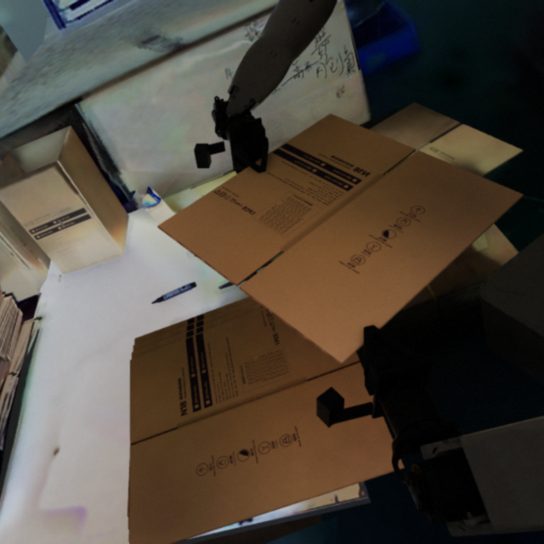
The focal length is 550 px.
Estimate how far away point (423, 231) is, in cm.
84.1
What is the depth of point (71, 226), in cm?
148.7
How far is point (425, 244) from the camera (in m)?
0.823
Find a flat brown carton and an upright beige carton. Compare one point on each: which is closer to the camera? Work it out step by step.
Flat brown carton: at (353, 244), depth ≈ 84.1 cm
Upright beige carton: at (71, 211), depth ≈ 144.8 cm
Depths: 84.1 < 144.8
Closer to the camera: flat brown carton
